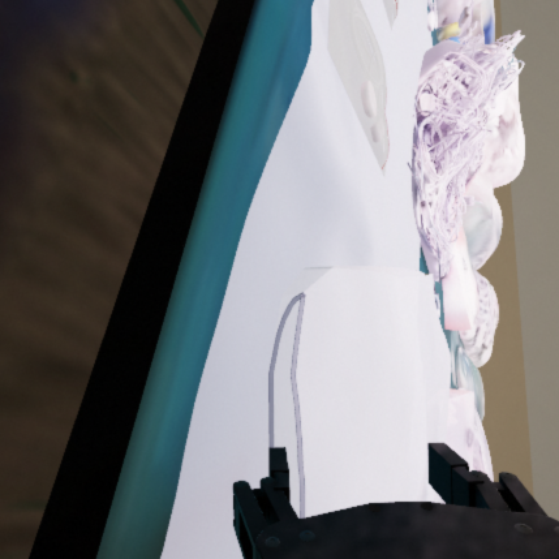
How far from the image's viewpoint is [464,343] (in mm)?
956

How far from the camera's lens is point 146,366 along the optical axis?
0.458ft

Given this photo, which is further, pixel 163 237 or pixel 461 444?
pixel 461 444

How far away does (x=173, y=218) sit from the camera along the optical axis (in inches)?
6.49

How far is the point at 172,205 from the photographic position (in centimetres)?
16.9

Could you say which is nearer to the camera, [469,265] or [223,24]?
[223,24]

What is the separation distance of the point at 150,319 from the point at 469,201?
1.949 ft

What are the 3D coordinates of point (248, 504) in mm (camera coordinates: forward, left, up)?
(143, 11, -74)

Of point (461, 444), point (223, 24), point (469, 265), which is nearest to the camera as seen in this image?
point (223, 24)

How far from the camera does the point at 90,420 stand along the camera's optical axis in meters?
0.141

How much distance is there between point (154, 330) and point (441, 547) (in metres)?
0.105

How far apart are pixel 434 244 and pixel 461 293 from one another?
0.158 metres

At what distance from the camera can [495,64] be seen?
57.3 cm

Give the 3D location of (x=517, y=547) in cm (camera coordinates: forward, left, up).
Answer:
(11.4, -6.1, -6.9)

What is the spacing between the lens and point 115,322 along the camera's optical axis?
0.511 feet

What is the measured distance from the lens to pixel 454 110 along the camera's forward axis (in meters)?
0.534

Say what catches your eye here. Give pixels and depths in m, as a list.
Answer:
- filled zip bag (355,65): 0.298 m

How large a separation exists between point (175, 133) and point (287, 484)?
0.506 ft
